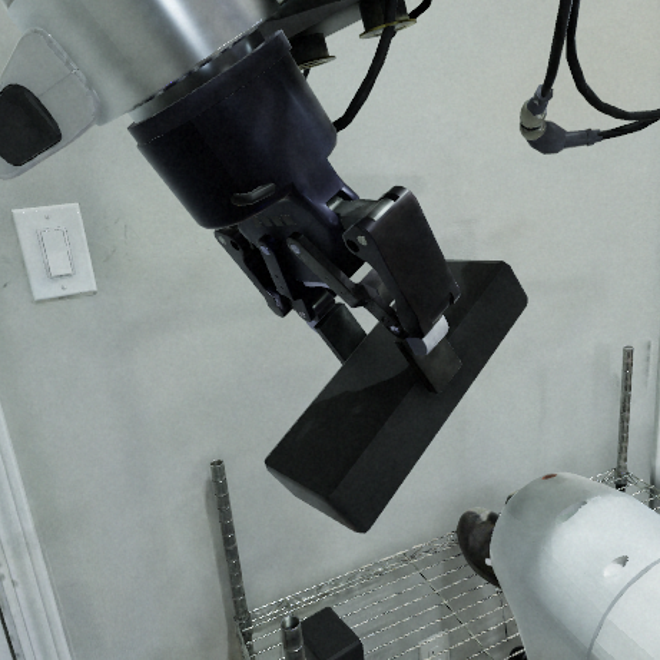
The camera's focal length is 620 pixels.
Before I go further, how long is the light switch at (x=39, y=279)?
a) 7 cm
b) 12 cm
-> b
